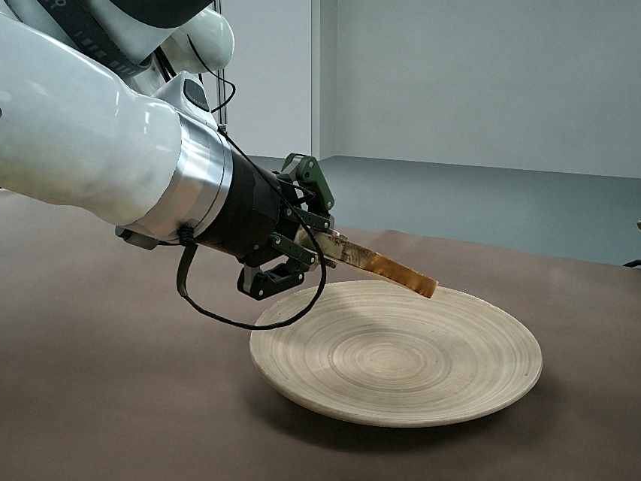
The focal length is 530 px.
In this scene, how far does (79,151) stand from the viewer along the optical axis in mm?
278

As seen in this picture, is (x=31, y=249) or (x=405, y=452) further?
(x=31, y=249)

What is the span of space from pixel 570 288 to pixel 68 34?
74.7 cm

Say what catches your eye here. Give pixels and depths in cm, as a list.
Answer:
- toast (387,266): 49.2 cm

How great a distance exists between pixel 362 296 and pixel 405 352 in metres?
0.117

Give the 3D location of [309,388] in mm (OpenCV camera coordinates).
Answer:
(-10, 139, 493)

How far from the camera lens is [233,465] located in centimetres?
44.0

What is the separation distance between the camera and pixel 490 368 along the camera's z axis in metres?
0.536

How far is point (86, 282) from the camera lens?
0.813 m

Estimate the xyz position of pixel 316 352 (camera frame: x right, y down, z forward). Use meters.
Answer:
(-0.004, 0.123, 0.576)

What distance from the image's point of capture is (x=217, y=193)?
350mm

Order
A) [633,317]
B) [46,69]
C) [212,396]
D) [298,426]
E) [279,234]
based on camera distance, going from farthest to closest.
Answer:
[633,317] → [212,396] → [298,426] → [279,234] → [46,69]

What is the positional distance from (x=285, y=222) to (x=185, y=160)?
0.140m

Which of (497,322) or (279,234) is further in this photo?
(497,322)

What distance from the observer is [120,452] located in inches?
17.91

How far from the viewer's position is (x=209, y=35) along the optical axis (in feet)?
2.938

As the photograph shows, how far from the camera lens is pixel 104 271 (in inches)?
33.79

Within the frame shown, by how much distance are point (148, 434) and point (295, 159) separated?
280 millimetres
